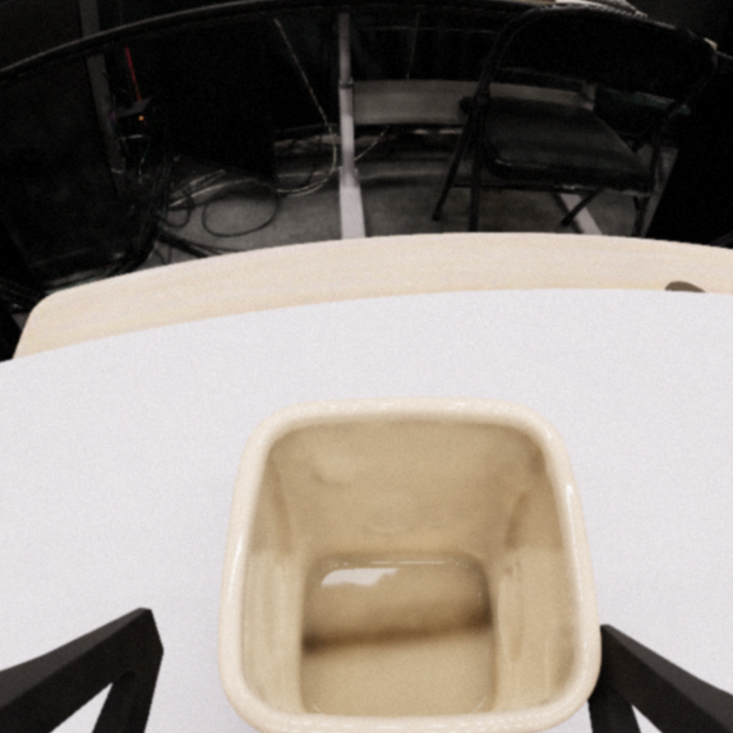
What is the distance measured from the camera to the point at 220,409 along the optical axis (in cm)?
26.9

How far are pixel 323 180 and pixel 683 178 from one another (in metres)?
1.138

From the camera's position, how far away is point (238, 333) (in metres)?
0.307

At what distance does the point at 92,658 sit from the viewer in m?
0.070

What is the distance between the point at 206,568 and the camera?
0.685 ft

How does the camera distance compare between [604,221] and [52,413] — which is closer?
[52,413]

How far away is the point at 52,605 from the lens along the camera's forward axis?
19.4 cm

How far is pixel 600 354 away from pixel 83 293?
0.396 meters

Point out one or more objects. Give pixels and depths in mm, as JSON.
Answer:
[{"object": "folding chair", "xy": [612, 52], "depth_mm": 751}, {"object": "beige square cup", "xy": [378, 562], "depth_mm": 202}]

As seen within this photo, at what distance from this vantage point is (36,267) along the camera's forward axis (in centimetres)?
131.6

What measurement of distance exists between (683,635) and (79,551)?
0.975 feet

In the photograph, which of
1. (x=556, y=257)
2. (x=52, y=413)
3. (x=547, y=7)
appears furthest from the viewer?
(x=547, y=7)

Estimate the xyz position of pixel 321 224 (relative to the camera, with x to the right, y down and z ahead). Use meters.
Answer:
(-0.138, -0.439, 1.520)

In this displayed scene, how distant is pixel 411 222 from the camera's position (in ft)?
4.961

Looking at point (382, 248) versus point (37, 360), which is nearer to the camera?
point (37, 360)

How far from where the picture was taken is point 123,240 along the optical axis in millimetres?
1327

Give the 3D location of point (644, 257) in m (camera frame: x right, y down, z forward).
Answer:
(0.242, -0.108, 0.401)

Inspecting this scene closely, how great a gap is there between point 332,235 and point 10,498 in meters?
1.325
